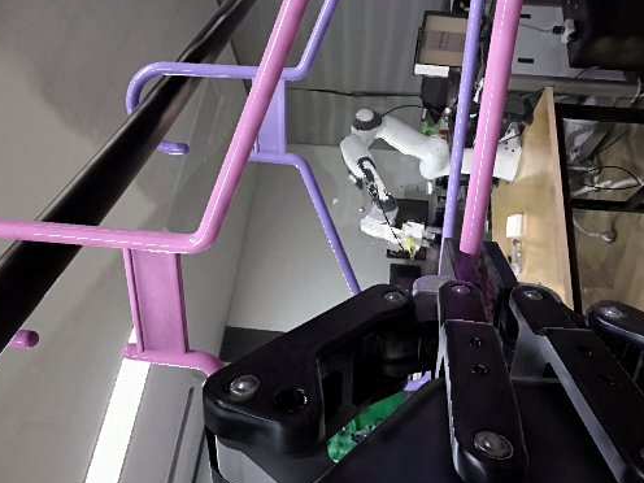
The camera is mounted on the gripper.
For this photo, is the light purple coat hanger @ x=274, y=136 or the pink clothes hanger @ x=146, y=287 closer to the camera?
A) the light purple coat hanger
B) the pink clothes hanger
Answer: B
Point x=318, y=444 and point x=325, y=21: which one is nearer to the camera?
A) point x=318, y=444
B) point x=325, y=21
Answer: A
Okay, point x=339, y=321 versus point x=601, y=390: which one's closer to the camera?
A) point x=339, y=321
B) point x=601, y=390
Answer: B
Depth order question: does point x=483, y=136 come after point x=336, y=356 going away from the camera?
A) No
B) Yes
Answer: B
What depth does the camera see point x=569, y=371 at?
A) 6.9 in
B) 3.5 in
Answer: B
